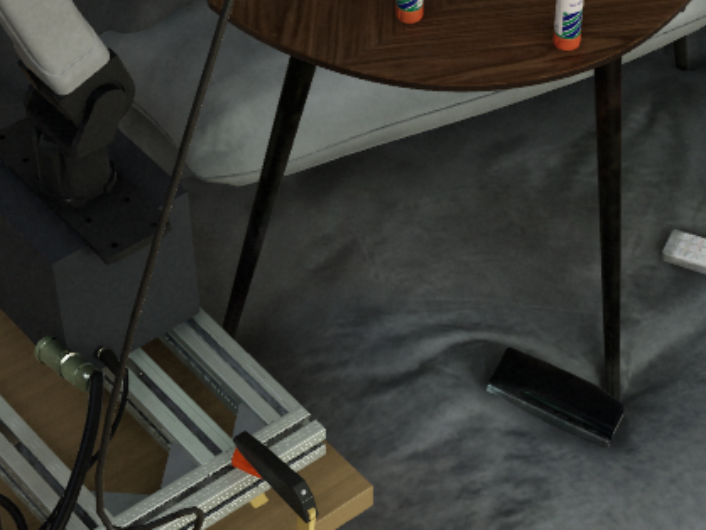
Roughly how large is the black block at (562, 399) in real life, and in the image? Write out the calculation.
Physical size ≈ 15.4 cm
Opposite edges: (496, 366), (617, 426)
Apparent size = √((617 - 496)² + (426 - 366)²) = 135 px
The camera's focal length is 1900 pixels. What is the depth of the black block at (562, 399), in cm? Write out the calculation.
Distance from the camera = focal length × physical size / apparent size = 1900 × 15.4 / 135 = 216.7 cm
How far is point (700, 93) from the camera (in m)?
2.594
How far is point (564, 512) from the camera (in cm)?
205.2
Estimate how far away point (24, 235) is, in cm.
165.5
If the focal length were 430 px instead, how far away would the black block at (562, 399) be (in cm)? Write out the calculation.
Distance from the camera = focal length × physical size / apparent size = 430 × 15.4 / 135 = 49.1 cm
